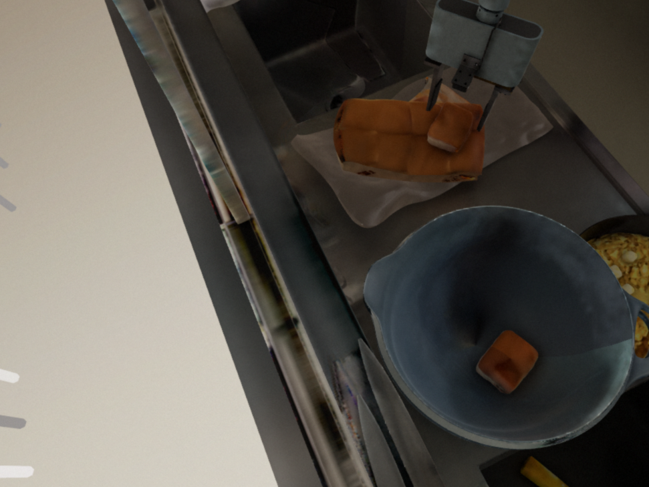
Question: Which is at less depth: the crumpled sheet at (x=363, y=202) or the kitchen knife at (x=400, y=424)?
(A) the kitchen knife
(B) the crumpled sheet
Answer: A

Question: In this picture, how far from the camera is the blue bowl at (x=509, y=266)?
(A) 0.81 m
(B) 0.40 m
Answer: A

Question: Which is farther out, the bread roll at (x=452, y=125) or the surface at (x=250, y=326)?
(A) the bread roll at (x=452, y=125)
(B) the surface at (x=250, y=326)
Answer: A

Question: The surface at (x=402, y=61): how much farther than the surface at (x=487, y=385)?
(A) 0.64 m
(B) 1.12 m
(C) 1.96 m
(D) 0.37 m
Answer: A

Question: please estimate depth for the black frying pan at (x=645, y=223)
(A) 1.62 m
(B) 3.13 m
(C) 0.84 m
Answer: C

Question: Can you tell if the surface at (x=377, y=45) is closer to the camera than the surface at (x=408, y=19)?
(A) Yes
(B) No
Answer: B

Question: What depth does the camera see the surface at (x=359, y=468) at?
(A) 1.66 m
(B) 0.53 m
(C) 0.78 m
(D) 1.13 m
Answer: B

Question: What is the Euclidean distance between the kitchen knife at (x=400, y=424) and the crumpled sheet at (x=363, y=202)?
(A) 0.22 m
(B) 0.44 m
Answer: B

